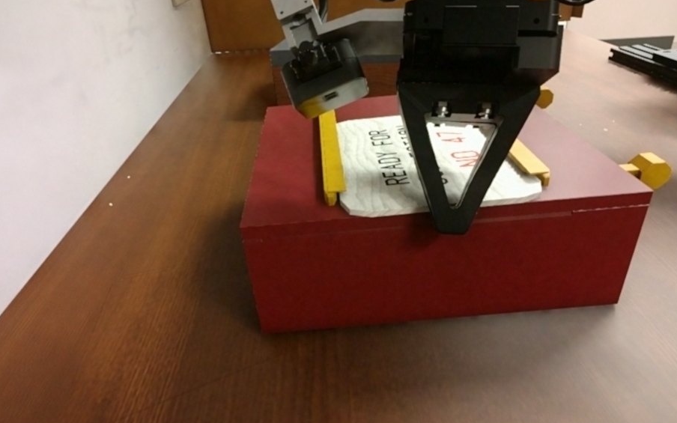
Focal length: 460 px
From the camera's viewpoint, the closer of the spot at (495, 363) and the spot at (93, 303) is the spot at (495, 363).
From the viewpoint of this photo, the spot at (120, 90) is 57 centimetres away.
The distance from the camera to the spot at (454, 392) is 25 centimetres.
